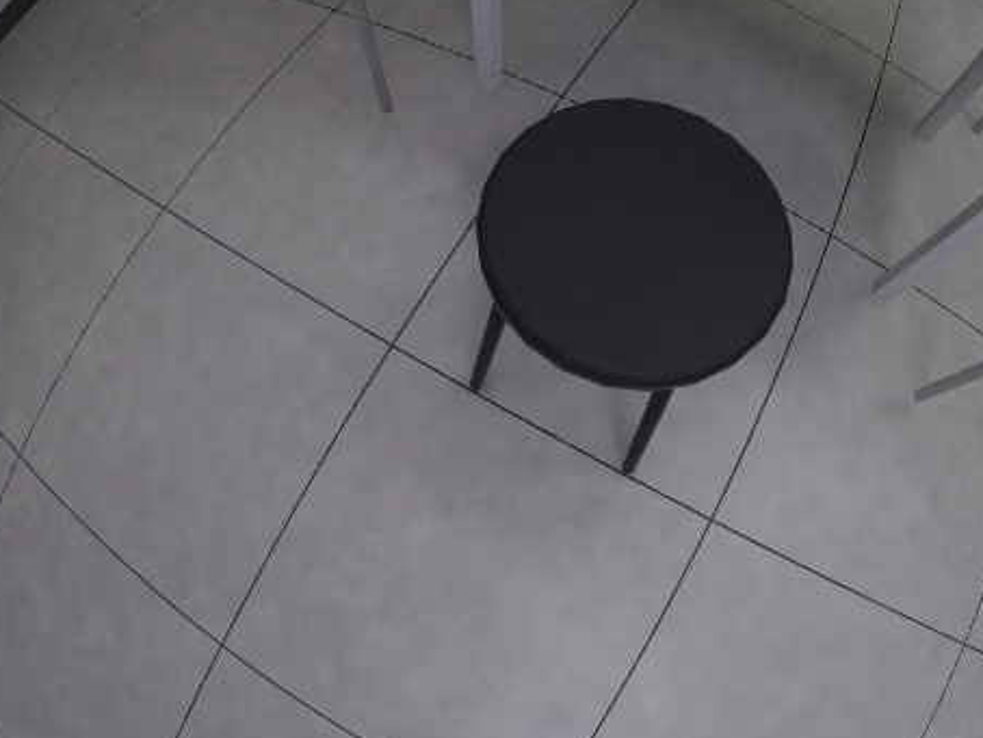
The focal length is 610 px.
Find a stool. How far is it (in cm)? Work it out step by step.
Location: (620, 217)
Endpoints: (480, 194), (755, 345)
Apparent size = √((755 − 480)² + (345 − 194)²) = 314 px
Physical size ≈ 29.5 cm
Distance = focal length × physical size ÷ apparent size = 610 × 29.5 ÷ 314 = 57.3 cm
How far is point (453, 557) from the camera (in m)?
0.916
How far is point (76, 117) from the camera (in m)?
1.115
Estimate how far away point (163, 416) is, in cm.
94.4
